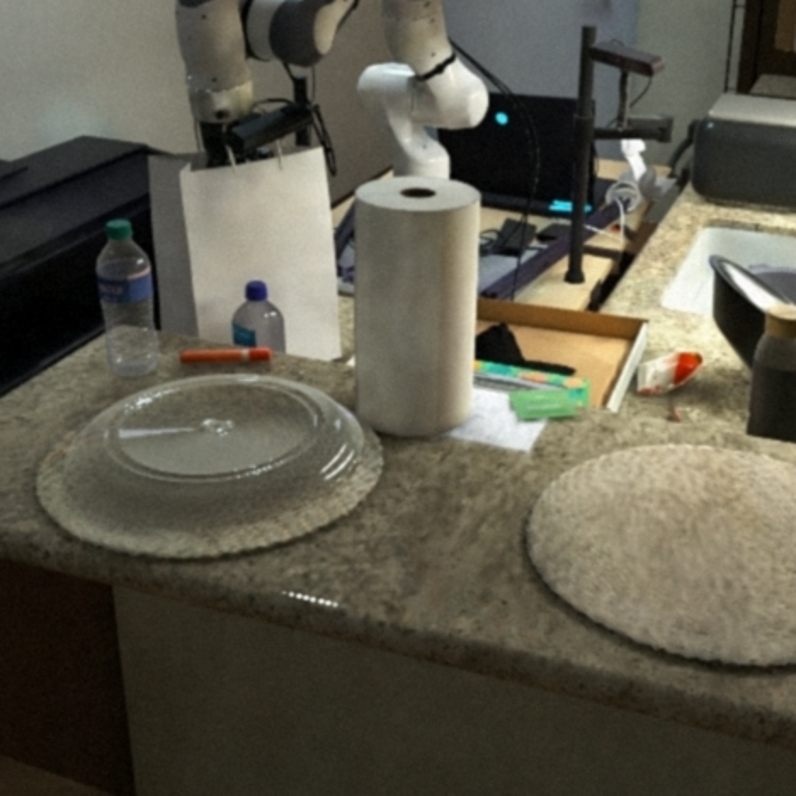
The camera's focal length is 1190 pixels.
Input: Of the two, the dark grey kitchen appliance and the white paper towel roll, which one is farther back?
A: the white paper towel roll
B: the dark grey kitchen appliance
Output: B
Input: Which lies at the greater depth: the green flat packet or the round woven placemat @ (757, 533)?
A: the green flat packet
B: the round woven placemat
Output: A
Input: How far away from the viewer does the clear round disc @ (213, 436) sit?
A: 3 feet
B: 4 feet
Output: B
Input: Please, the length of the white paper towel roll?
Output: 1 foot.
